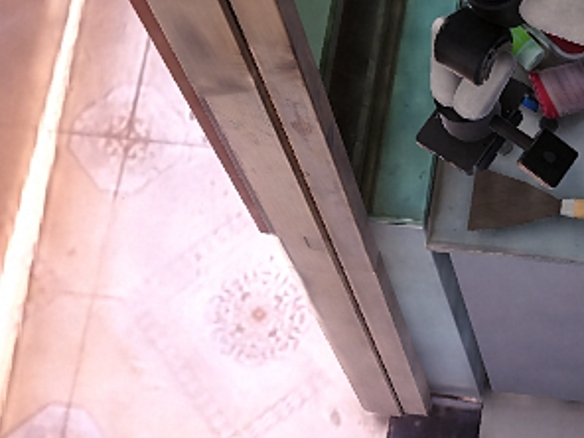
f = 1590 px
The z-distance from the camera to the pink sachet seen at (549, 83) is 1.8 m.
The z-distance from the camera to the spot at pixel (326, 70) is 1.8 m.
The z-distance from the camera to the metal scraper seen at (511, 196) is 1.8 m.
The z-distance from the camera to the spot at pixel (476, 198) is 1.8 m.
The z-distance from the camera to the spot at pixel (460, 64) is 1.4 m.
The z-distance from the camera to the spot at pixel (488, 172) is 1.8 m.
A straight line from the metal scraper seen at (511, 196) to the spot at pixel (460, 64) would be 0.4 m long.
